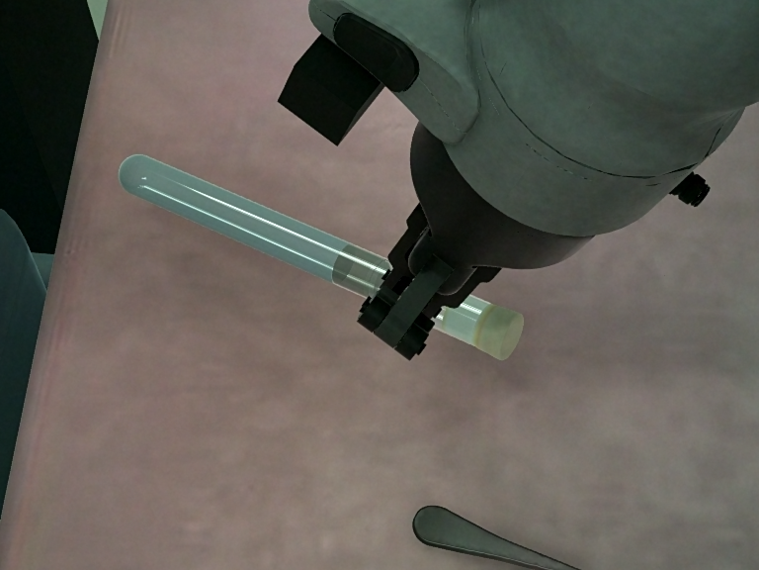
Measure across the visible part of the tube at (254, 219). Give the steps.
Real size ≈ 1.9 cm
Edge pixels: (244, 244), (262, 204)
Size in pixels = √((262 − 244)² + (244 − 204)²) = 44 px
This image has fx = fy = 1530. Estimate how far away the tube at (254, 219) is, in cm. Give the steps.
Distance from the camera = focal length × real size ÷ size in pixels = 1530 × 1.9 ÷ 44 = 66.1 cm
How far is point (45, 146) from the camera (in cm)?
107.0
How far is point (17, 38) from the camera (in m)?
1.000
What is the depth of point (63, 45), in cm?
108.9
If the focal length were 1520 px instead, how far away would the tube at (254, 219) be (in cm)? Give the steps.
Distance from the camera = focal length × real size ÷ size in pixels = 1520 × 1.9 ÷ 44 = 65.6 cm
